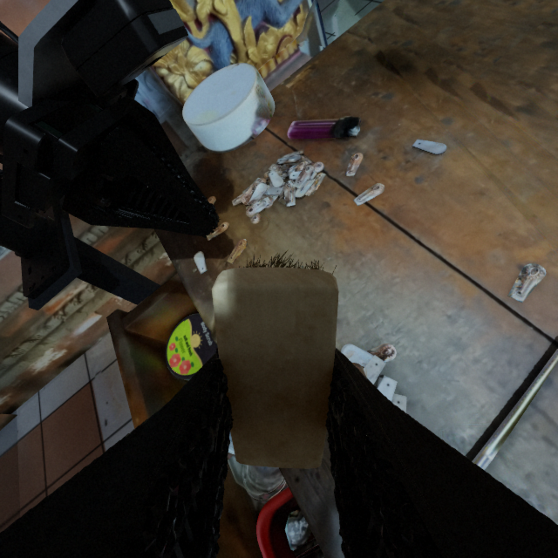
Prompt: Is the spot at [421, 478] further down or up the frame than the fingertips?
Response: Down.

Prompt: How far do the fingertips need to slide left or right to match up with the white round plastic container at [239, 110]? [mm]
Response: 40mm left.

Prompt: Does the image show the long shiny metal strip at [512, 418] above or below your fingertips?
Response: Below.

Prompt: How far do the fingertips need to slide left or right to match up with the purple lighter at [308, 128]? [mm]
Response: 34mm right.

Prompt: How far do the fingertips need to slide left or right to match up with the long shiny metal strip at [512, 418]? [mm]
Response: 125mm right.

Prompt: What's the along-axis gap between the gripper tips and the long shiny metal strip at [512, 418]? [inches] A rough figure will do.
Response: 1in.

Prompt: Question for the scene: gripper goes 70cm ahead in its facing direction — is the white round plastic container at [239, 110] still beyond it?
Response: No.

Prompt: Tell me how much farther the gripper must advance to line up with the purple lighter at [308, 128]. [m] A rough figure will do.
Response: 0.29m.

